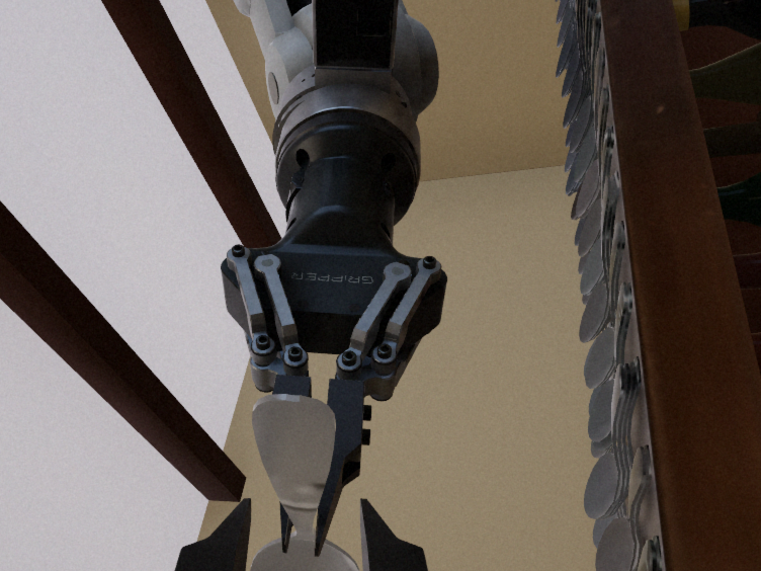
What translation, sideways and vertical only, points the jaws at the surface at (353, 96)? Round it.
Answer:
0.02m to the right, then 0.12m up
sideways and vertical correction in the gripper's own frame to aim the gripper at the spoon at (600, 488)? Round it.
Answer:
0.21m to the right, then 0.16m down
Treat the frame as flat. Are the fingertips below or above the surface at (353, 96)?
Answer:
Below
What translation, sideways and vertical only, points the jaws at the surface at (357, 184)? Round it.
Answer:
0.02m to the right, then 0.08m up
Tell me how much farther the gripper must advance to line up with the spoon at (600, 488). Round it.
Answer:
Roughly 0.30m
